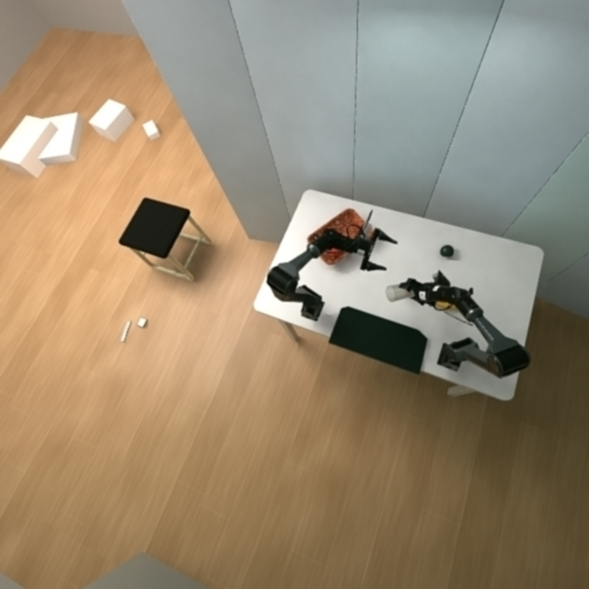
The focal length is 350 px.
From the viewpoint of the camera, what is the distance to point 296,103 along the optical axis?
4.643ft

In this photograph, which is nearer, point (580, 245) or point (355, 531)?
point (580, 245)

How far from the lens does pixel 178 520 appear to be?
6.839ft

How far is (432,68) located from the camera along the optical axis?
117.3 centimetres

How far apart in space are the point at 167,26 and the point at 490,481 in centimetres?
259.7

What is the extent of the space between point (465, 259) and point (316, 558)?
177.9 cm

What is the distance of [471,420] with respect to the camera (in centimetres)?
204.7

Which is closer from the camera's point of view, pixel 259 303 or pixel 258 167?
pixel 259 303

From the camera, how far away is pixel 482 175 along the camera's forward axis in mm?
1501

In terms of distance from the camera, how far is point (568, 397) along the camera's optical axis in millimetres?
2017

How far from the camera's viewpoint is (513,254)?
1585mm

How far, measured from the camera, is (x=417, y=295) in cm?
128.4

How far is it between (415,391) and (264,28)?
1.970m

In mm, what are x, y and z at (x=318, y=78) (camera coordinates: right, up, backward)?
(91, 805, -1300)

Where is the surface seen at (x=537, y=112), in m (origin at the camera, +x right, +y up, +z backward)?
(0.814, 0.608, -1.165)

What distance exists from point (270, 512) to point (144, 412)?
1035mm

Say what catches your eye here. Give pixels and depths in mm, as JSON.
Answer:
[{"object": "stool", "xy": [153, 223], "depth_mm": 2308}]

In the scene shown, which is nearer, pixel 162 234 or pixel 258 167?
pixel 258 167
